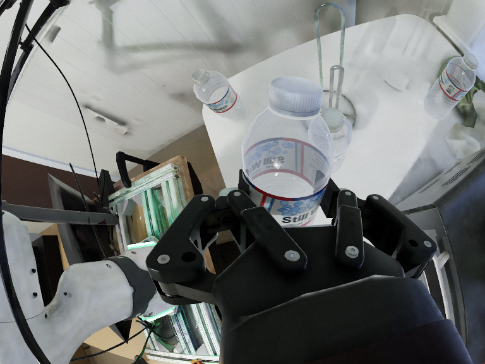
the clear water bottle at (x=454, y=78) up/down from approach axis (gripper frame): Up: 145 mm
sideways offset of the clear water bottle at (x=454, y=78) from fingertips: Right: 334 mm
the grey metal wire stand at (x=338, y=91) depth along approach from the fingertips: 102 mm
approach-axis distance from fingertips to the clear water bottle at (x=454, y=78): 106 mm
the grey metal wire stand at (x=338, y=91) lateral offset from jaws: Right: 88 mm
wrist frame vert delta from the gripper's centerline to the grey metal wire stand at (x=338, y=91): Up: 72 mm
